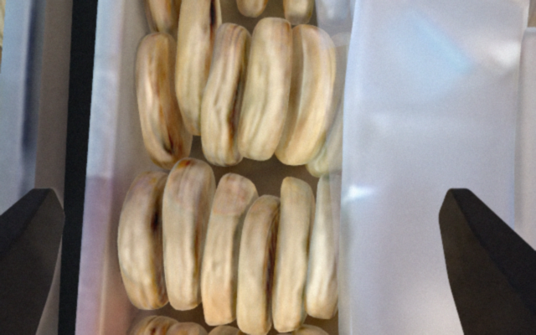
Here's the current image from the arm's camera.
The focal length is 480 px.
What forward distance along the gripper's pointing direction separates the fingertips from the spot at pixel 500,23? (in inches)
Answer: 7.1 in.
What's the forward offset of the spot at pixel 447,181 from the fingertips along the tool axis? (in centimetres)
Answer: 11.1 cm.
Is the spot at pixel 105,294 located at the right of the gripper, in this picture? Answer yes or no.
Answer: No.
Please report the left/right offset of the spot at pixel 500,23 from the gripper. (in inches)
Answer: Right 5.4 in.
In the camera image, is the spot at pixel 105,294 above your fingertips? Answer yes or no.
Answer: No.
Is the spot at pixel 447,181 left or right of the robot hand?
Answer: Right.
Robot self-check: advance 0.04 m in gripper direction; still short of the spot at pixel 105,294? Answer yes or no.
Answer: Yes.
